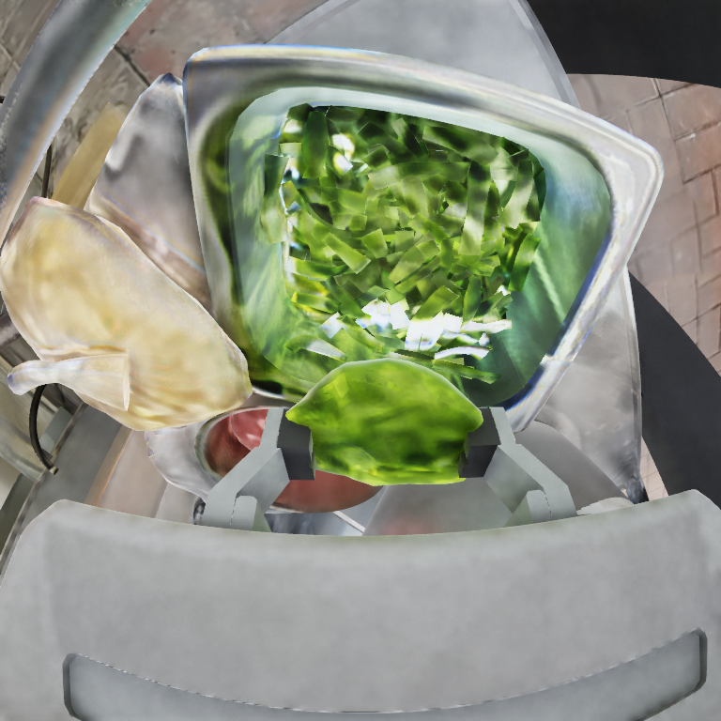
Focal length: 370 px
(1) Tell me the distance from the viewpoint to the point at (168, 647). No need to be exact. Reply in plain English.
Solution: The camera is 5 centimetres from the point at (168, 647).
(2) Depth-wise, how much farther is the point at (345, 300) than the point at (465, 419)? No need to be exact. Reply in plain English.
Solution: Around 7 centimetres deeper.
(3) Which lies at a shorter distance from the camera: the point at (670, 397) or the point at (178, 548)? Reply in plain English.
Solution: The nearer one is the point at (178, 548).
(4) How far off is the point at (690, 504) from whoever took this picture? No need to be exact. Reply in plain English.
Solution: The point at (690, 504) sits about 7 centimetres away.
